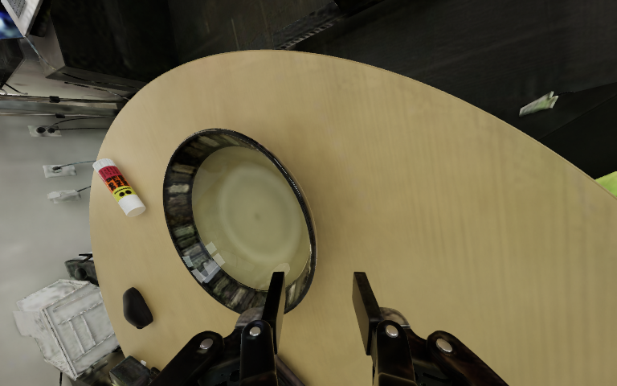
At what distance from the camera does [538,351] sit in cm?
17.6

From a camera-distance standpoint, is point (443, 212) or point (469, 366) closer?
point (469, 366)

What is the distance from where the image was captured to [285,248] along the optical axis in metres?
0.250

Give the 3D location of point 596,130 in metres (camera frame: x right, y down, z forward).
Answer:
(0.376, -0.081, 0.282)

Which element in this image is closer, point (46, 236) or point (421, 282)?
point (421, 282)

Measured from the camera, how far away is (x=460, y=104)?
0.161 meters

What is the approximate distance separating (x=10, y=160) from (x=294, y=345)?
5.711 ft

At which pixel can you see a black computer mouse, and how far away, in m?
(132, 314), 0.467 m

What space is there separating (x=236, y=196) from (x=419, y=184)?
0.663 ft

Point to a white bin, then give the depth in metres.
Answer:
(70, 305), 0.944 metres

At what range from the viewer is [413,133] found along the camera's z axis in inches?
7.06

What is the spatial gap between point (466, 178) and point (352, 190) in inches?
3.64

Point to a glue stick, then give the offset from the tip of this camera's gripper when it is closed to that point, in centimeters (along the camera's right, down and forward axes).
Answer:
[108,167], offset (-36.1, -10.2, 24.6)

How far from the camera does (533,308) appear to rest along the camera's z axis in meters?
0.171

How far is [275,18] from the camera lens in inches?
37.09

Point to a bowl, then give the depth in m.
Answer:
(265,211), 0.253 m

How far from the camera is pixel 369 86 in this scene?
7.29 inches

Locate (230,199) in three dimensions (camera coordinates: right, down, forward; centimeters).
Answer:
(-9.9, 0.9, 27.3)

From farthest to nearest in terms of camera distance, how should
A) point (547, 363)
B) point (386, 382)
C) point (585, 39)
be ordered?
1. point (585, 39)
2. point (547, 363)
3. point (386, 382)

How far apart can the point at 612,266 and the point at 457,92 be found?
75.8cm

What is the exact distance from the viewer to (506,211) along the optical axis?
0.164 metres
